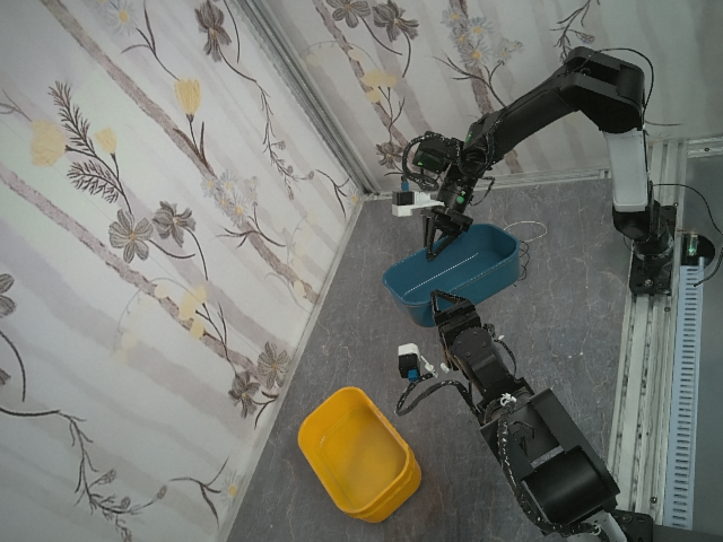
[request] how far the yellow tray at (351, 459) from point (200, 470)
[reply] 32 centimetres
[request] Say the depth of point (639, 203).
[reply] 112 centimetres
[request] From the camera, how far is point (228, 97)?
[reply] 143 centimetres
[request] which is deeper the yellow tray at (351, 459) or point (532, 110)
[reply] the yellow tray at (351, 459)
